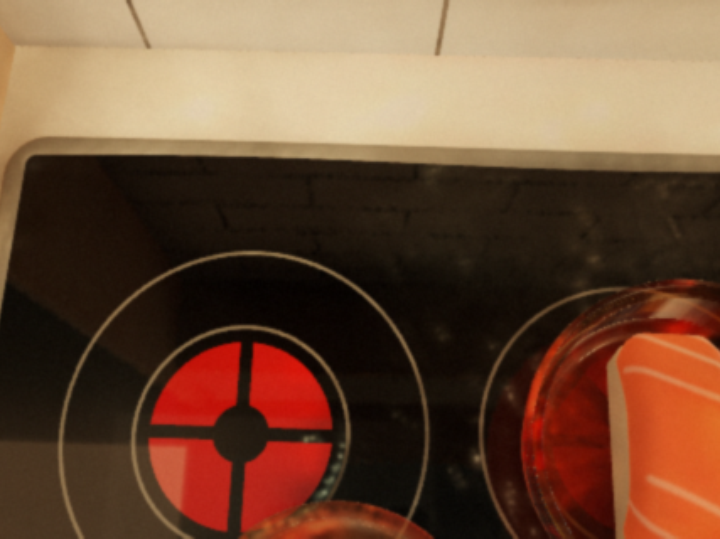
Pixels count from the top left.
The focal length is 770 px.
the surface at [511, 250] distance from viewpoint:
0.238 meters
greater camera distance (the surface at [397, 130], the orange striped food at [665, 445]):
the surface at [397, 130]
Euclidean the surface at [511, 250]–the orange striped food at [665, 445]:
0.074 meters
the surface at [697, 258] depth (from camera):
0.238 meters
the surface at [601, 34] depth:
0.251 meters
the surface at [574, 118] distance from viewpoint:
0.257 meters
